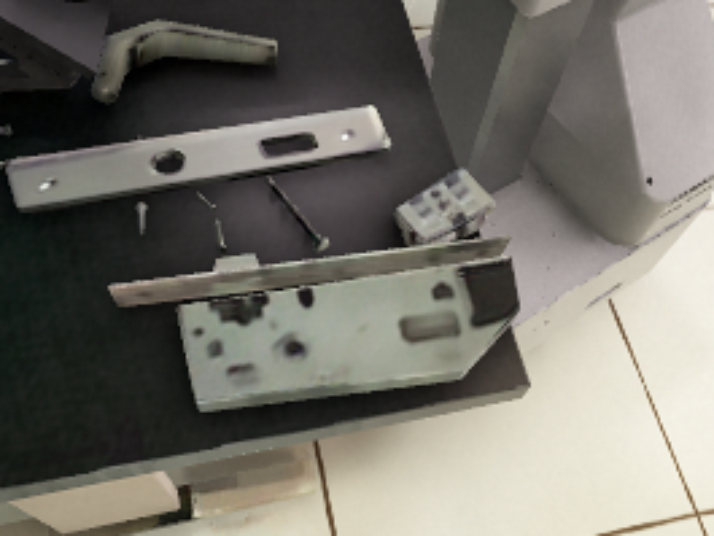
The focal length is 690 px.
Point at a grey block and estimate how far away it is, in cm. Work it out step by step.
Position in the image: (451, 211)
Endpoints: (404, 239), (484, 188)
Size in pixels = sqrt((484 - 404)^2 + (239 - 188)^2) = 95 px
Actual size ≈ 4.9 cm
Distance from the camera = focal length * actual size / size in pixels = 690 * 4.9 / 95 = 35.6 cm
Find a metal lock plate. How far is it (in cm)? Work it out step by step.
Position in the image: (246, 152)
Endpoints: (10, 187), (382, 125)
Size in pixels = sqrt((382 - 10)^2 + (187 - 125)^2) = 377 px
Actual size ≈ 18.4 cm
Distance from the camera = focal length * actual size / size in pixels = 690 * 18.4 / 377 = 33.7 cm
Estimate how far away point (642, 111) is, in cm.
88.4
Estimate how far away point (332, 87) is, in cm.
38.5
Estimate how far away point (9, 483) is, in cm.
27.6
